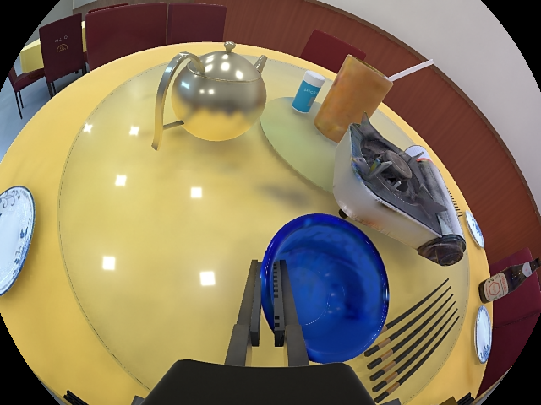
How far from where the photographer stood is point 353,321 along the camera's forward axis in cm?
12.4

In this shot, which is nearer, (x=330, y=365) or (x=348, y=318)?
(x=330, y=365)

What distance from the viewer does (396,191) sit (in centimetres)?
23.1

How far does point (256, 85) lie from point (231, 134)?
6.9 centimetres

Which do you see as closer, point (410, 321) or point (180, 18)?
point (410, 321)

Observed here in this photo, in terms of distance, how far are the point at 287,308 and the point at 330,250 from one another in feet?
0.299

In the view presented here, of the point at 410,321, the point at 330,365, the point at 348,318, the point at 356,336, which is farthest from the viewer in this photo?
the point at 410,321

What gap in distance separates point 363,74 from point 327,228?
281 millimetres

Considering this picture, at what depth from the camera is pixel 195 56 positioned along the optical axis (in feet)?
0.508

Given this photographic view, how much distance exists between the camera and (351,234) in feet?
0.473

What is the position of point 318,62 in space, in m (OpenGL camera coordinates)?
(0.340, 1.001, -1.163)

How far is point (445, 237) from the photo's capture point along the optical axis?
0.196 m

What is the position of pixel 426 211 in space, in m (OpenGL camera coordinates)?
(0.213, -0.012, -0.217)

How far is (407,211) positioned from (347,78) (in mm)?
242

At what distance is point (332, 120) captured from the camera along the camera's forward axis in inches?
13.60

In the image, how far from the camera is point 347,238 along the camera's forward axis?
14.7 cm

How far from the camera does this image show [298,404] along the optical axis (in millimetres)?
12
